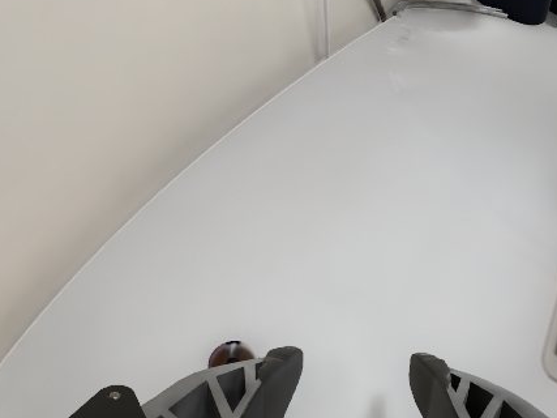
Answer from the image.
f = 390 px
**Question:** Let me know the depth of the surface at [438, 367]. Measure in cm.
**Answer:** 9.0cm.

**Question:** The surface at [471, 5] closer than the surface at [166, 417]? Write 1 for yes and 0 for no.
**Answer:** 0

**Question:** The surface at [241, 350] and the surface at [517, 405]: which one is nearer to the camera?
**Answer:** The surface at [517, 405].

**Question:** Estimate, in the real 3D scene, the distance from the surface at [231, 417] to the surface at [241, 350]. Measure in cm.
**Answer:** 8.2cm.

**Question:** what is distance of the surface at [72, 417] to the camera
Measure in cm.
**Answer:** 5.2cm.

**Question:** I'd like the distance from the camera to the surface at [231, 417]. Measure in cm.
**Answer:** 6.7cm.

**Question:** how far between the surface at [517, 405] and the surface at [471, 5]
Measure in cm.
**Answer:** 46.3cm.

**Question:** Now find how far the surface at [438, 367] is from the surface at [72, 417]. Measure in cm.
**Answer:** 8.6cm.

